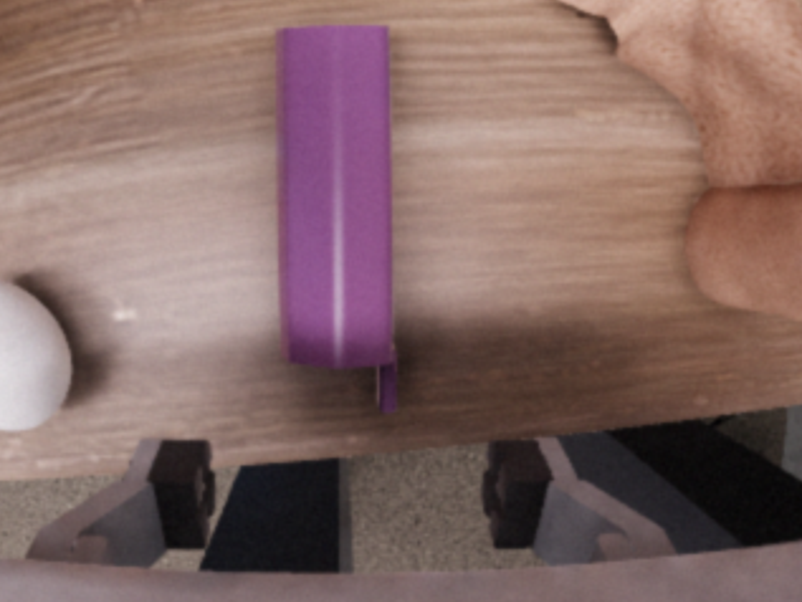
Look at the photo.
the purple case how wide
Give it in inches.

1.4

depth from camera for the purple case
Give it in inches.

7.4

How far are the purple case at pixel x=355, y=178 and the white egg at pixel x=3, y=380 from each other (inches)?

5.0

